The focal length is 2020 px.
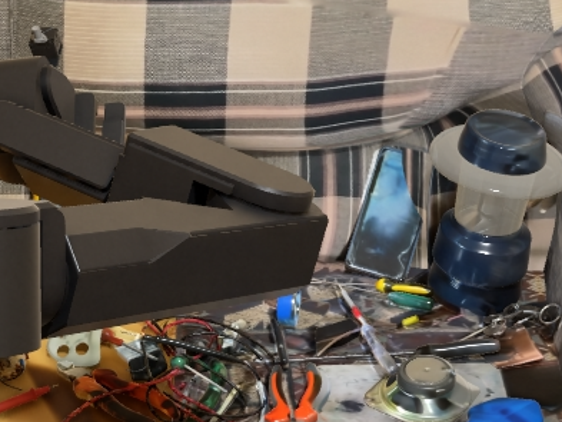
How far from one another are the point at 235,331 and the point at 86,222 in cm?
74.1

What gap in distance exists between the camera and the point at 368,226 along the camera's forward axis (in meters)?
2.381

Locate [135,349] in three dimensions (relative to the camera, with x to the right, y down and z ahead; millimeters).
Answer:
(-159, 151, 2207)

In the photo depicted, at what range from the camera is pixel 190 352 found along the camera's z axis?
2.231 metres

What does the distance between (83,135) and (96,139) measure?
1.3 centimetres

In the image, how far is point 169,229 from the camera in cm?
157.9

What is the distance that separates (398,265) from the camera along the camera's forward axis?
7.755 feet

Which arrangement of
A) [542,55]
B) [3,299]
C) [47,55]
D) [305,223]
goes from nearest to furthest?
[3,299] < [305,223] < [47,55] < [542,55]

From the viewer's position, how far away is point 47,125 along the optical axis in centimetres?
180.4

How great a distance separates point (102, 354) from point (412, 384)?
0.346 m

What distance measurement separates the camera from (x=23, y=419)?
6.978ft

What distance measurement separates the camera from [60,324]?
150.2 cm

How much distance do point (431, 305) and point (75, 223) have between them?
0.855 m

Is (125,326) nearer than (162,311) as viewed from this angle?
No

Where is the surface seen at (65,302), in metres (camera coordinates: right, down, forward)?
(-0.160, 0.068, 1.497)

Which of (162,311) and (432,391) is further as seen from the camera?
(432,391)

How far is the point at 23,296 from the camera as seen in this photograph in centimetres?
142.4
